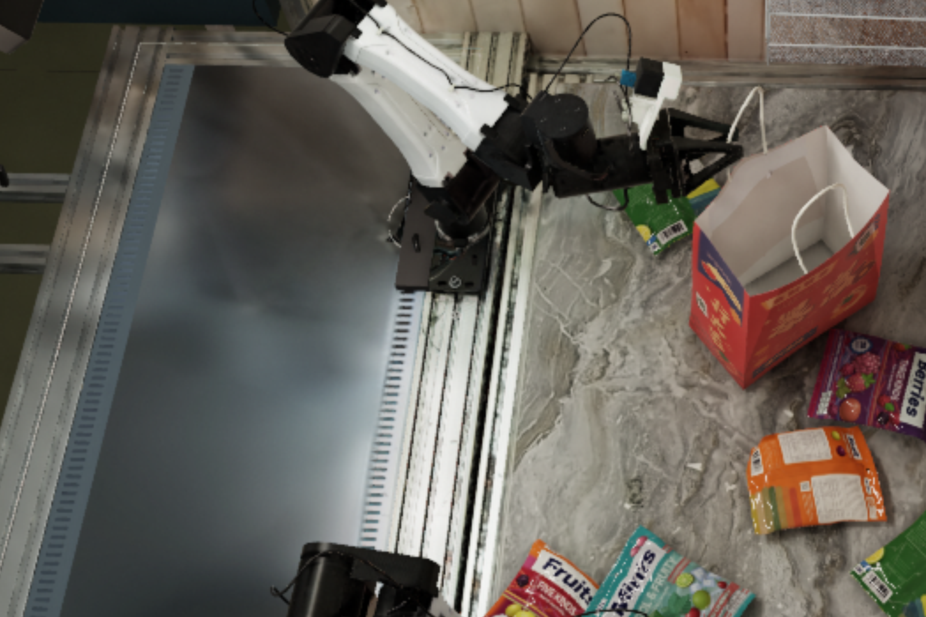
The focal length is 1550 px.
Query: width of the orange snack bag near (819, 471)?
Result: 0.15 metres
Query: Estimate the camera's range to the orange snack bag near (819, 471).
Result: 1.81 metres
